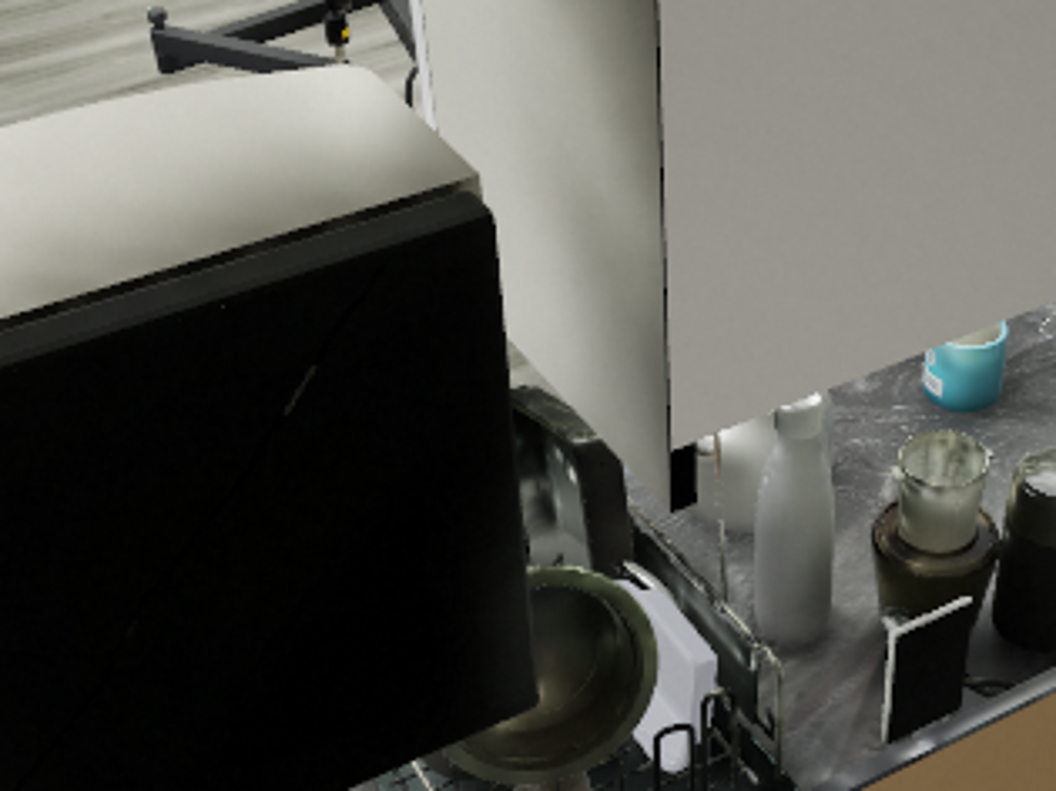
camera-to-bottle seen at (x=792, y=514) distance = 148cm.
required jaw opening for the bottle seen at (x=792, y=514) = 7cm.
